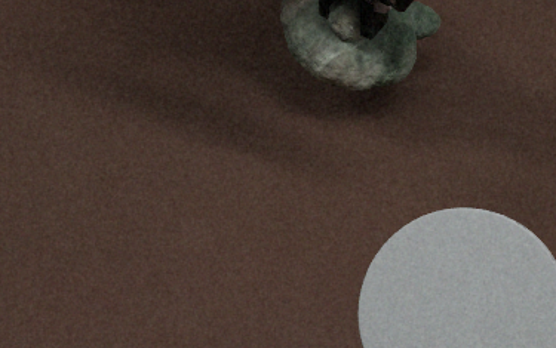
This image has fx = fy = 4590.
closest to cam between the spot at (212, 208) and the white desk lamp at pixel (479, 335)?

the white desk lamp at pixel (479, 335)

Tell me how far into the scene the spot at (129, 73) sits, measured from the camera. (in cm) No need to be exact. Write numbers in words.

three hundred one centimetres

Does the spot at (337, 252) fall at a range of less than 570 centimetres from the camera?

yep

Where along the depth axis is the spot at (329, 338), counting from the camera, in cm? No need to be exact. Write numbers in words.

two hundred eighty-six centimetres

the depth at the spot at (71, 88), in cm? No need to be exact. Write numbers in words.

three hundred one centimetres

